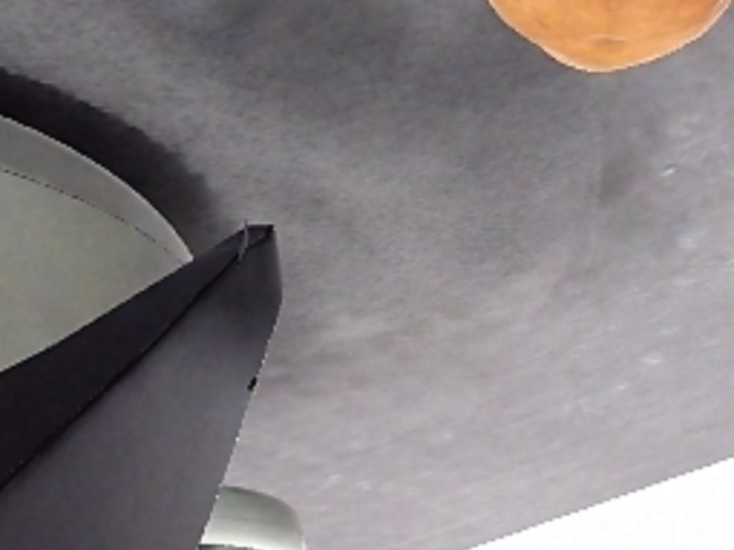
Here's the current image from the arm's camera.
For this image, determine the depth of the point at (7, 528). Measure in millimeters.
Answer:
Close to 98 mm.
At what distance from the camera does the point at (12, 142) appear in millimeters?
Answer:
Its depth is about 271 mm.
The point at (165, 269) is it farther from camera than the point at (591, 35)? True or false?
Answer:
true
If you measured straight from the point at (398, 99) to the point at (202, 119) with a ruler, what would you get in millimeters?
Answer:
Just about 54 mm.
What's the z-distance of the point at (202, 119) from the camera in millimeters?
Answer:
About 318 mm.
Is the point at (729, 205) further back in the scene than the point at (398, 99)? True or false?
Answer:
true
